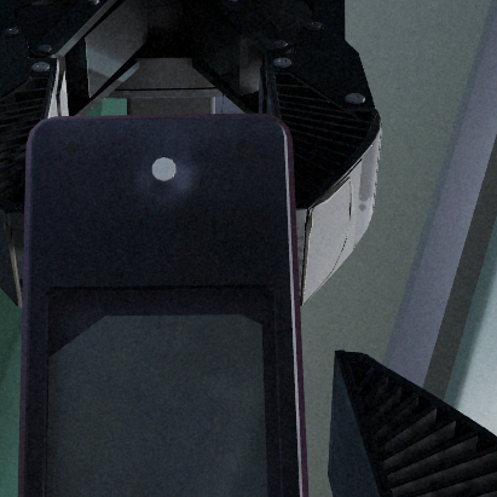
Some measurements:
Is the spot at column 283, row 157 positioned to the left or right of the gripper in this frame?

Right.

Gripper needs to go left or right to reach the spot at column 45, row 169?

Left.

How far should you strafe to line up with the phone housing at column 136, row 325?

0.3 cm to the left.

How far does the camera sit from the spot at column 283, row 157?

21.3 cm.

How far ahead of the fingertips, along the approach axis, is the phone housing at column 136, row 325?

1.1 cm.

